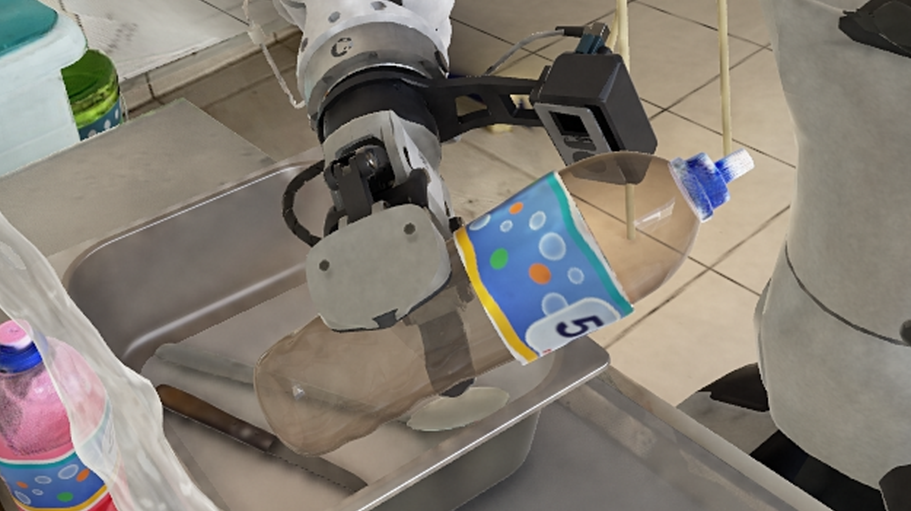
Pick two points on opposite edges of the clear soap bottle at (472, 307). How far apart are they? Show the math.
Physical span: about 22.3 cm
Edges: (267, 422), (748, 154)
Span in the image = sqrt((748 - 267)^2 + (422 - 154)^2) = 551 px
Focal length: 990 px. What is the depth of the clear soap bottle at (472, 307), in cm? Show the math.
Distance from the camera = focal length * physical span / span in the image = 990 * 22.3 / 551 = 40.1 cm
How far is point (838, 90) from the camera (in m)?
0.654
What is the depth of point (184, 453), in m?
0.693
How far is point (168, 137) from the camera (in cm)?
100.0
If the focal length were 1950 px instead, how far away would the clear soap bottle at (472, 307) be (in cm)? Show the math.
Distance from the camera = focal length * physical span / span in the image = 1950 * 22.3 / 551 = 78.9 cm
